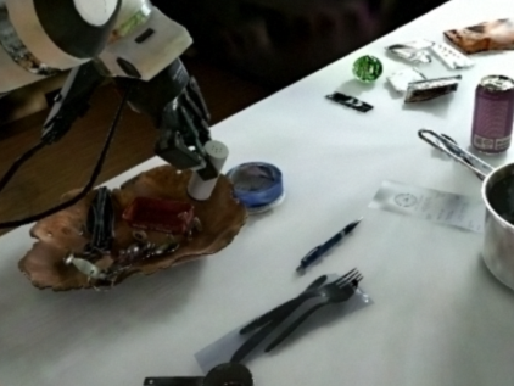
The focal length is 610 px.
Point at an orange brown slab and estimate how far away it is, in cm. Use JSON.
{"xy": [478, 38], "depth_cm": 139.6}
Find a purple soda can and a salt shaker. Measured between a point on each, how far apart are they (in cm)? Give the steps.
Purple soda can: at (487, 104), depth ≈ 98.1 cm
Salt shaker: at (201, 189), depth ≈ 76.8 cm
Gap across the image ≈ 45.1 cm
Depth gap = 98.1 - 76.8 = 21.3 cm
Straight-line distance = sqrt(gap across the image^2 + depth gap^2) = sqrt(45.1^2 + 21.3^2) = 49.9 cm
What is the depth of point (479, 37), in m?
1.40
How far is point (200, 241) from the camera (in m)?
0.86
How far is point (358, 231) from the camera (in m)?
0.89
